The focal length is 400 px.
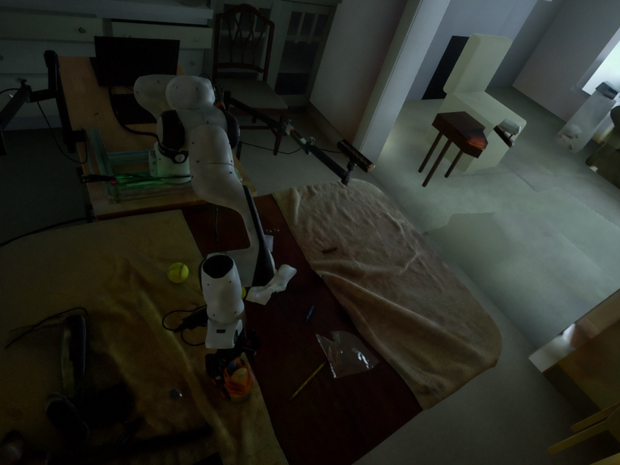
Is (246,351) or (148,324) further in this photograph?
(148,324)

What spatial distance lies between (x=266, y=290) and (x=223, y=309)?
0.39 meters

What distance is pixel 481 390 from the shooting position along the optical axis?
2.20 meters

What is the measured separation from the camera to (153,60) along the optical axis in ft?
6.18

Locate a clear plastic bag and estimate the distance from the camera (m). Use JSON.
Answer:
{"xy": [342, 359], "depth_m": 1.185}

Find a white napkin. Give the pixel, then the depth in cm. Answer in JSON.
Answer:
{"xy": [263, 292], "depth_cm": 127.5}

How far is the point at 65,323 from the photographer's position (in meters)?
1.04

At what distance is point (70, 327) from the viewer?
1.03m

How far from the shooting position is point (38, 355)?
101.3 centimetres

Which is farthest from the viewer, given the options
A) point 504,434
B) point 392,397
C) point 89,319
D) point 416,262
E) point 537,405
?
point 537,405

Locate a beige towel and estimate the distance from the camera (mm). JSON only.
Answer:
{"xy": [401, 297], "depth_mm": 1452}

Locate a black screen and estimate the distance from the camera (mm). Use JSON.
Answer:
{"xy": [120, 56], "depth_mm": 1802}

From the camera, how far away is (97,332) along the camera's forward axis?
108.3 centimetres

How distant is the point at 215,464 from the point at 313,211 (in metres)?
1.00

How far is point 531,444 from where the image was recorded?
204.9cm

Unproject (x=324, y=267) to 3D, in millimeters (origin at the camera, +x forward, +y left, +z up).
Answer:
(1453, -52, -129)

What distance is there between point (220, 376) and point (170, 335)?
21.2 cm

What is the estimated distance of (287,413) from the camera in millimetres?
1085

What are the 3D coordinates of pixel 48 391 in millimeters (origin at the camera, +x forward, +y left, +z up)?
(965, 634, -386)

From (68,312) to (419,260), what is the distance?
1233 mm

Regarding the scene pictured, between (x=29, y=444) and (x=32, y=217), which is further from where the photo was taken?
(x=32, y=217)
